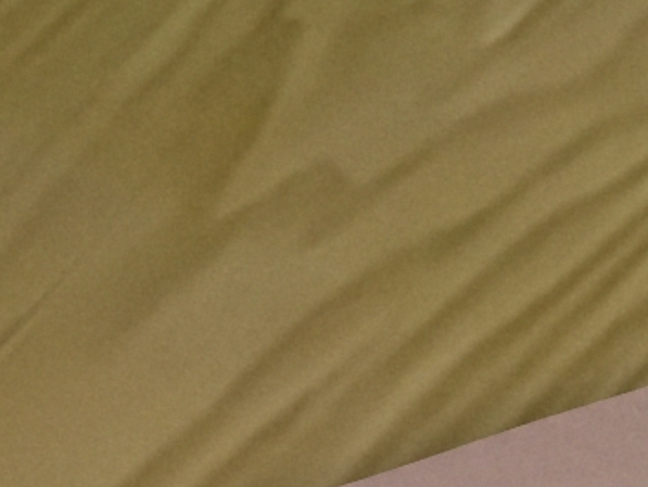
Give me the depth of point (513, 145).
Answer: It's about 13.3 inches away.
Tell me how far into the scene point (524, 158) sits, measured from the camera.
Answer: Depth: 13.2 inches.
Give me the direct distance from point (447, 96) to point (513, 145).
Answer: That's roughly 0.6 inches.
